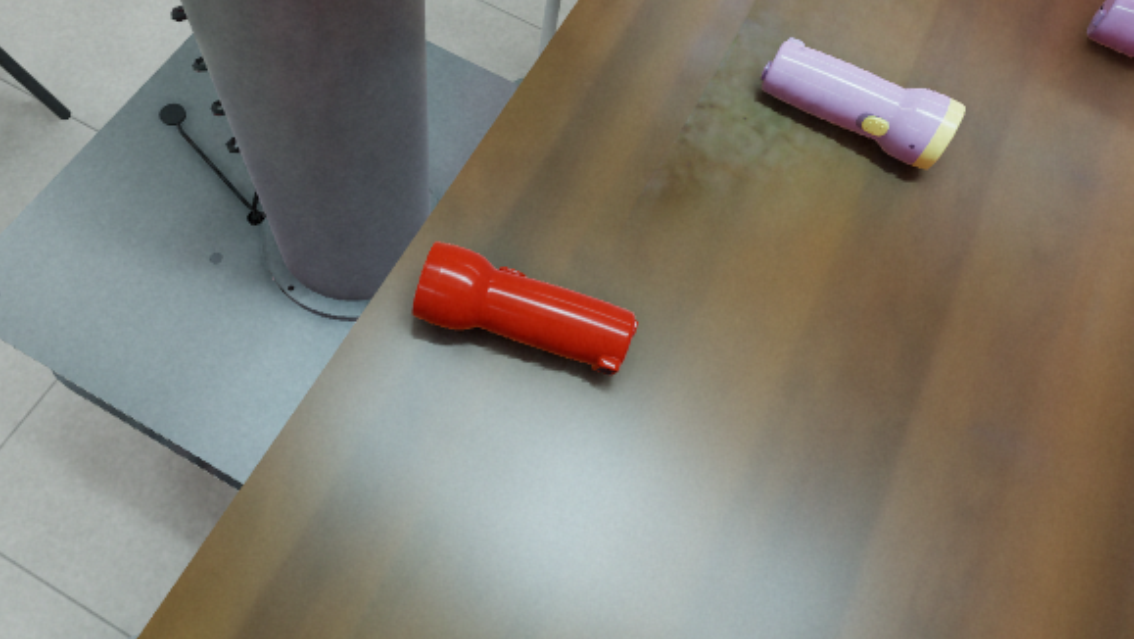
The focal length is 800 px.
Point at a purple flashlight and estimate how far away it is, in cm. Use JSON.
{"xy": [803, 75], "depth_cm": 50.8}
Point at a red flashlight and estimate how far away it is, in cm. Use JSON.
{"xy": [449, 269], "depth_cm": 42.2}
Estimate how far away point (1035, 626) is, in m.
0.415
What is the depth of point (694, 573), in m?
0.414
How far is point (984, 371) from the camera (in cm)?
47.1
